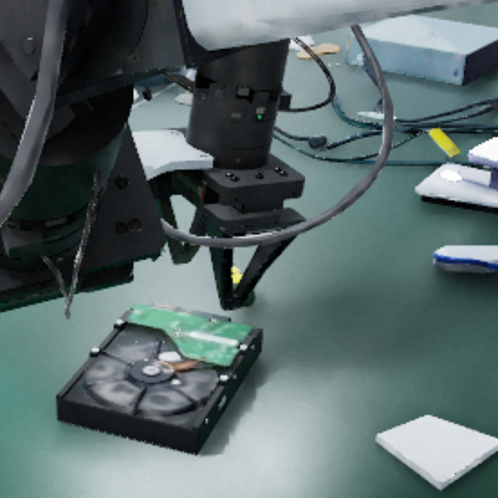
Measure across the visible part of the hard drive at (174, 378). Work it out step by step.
Actual size ≈ 10.5 cm
Endpoints: (88, 357), (234, 393)
Apparent size = √((234 − 88)² + (393 − 357)²) = 150 px
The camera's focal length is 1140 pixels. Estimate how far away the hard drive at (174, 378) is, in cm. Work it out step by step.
Depth = focal length × actual size / apparent size = 1140 × 10.5 / 150 = 79.8 cm
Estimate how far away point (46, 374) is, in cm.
83.2
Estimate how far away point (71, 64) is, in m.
0.31
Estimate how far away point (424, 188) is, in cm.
110.0
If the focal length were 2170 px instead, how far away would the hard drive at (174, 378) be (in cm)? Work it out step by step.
Depth = focal length × actual size / apparent size = 2170 × 10.5 / 150 = 151.9 cm
